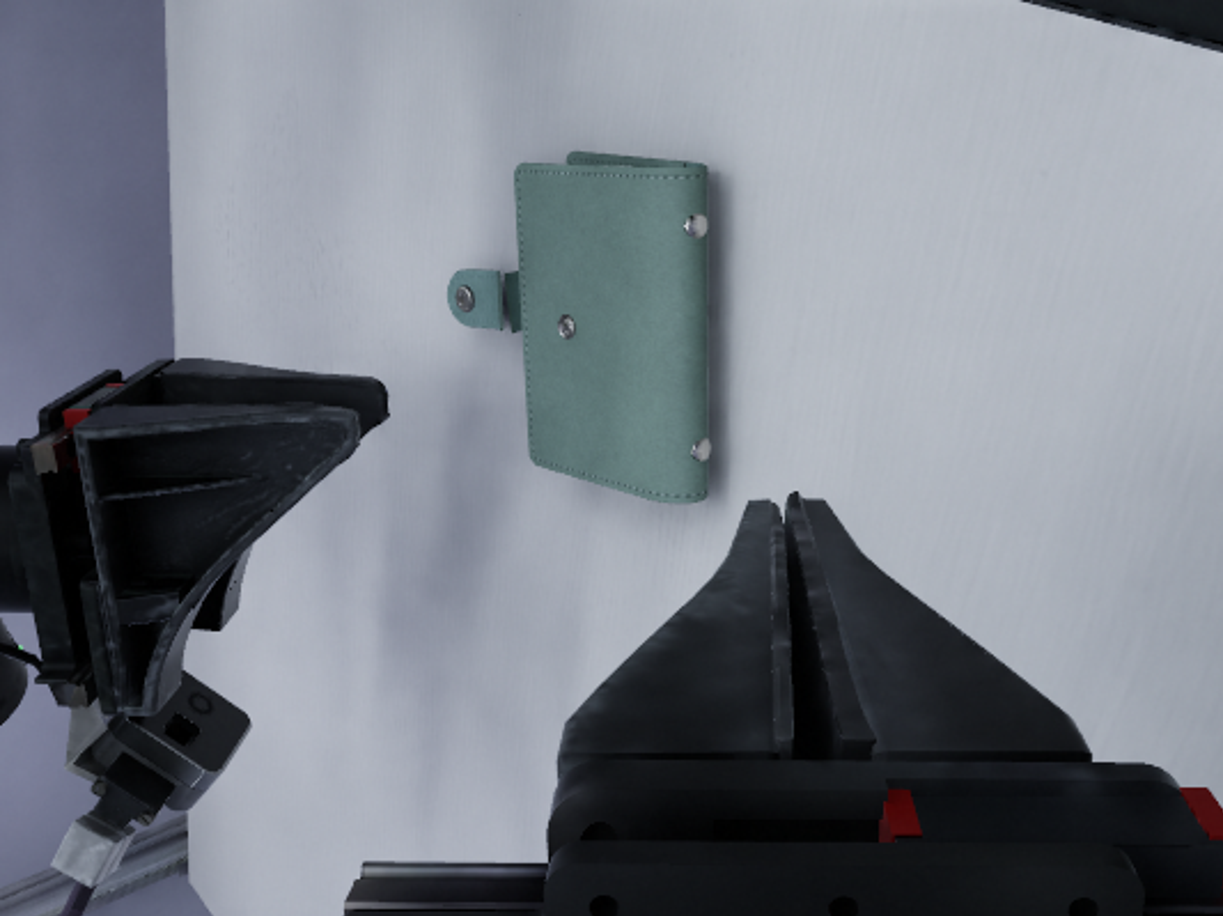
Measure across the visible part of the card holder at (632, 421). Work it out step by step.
True size ~ 11.0 cm
Edges: (606, 154), (609, 486)
Size in the image = sqrt((609 - 606)**2 + (486 - 154)**2) = 332 px
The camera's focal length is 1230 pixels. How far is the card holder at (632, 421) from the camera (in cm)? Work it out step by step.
Depth = focal length * true size / size in the image = 1230 * 11.0 / 332 = 40.8 cm
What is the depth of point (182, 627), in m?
0.399
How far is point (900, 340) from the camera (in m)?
0.340
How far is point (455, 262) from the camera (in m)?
0.487
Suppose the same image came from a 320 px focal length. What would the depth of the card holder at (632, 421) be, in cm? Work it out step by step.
Depth = focal length * true size / size in the image = 320 * 11.0 / 332 = 10.6 cm
